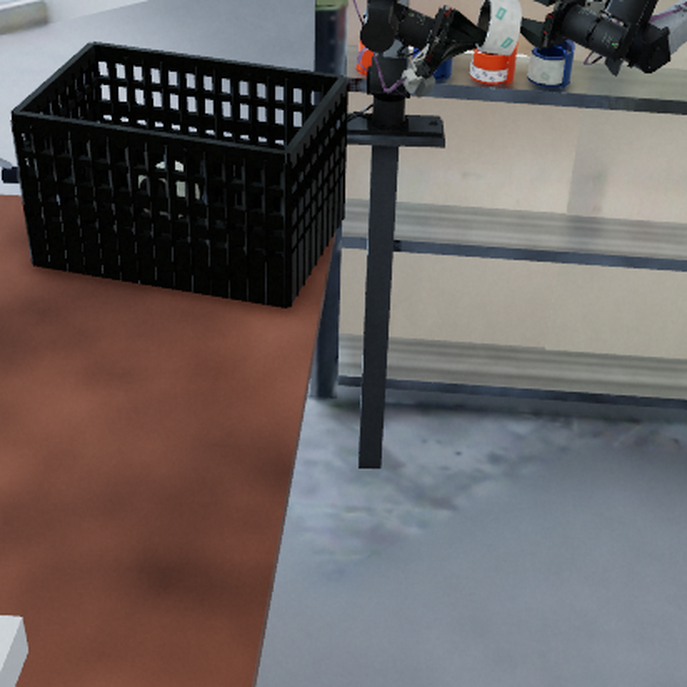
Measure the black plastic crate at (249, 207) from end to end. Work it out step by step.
Real span: about 52.9 cm
Edge pixels: (15, 150), (344, 195)
Span in pixels = sqrt((344 - 15)^2 + (195 - 150)^2) = 332 px
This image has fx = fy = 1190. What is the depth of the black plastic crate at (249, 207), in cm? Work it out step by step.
Depth = focal length * real span / span in pixels = 1190 * 52.9 / 332 = 189.6 cm
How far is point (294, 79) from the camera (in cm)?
195.7
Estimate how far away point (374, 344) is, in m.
2.553
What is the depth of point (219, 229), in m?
1.805
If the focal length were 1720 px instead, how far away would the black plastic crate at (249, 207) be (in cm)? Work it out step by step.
Depth = focal length * real span / span in pixels = 1720 * 52.9 / 332 = 274.1 cm
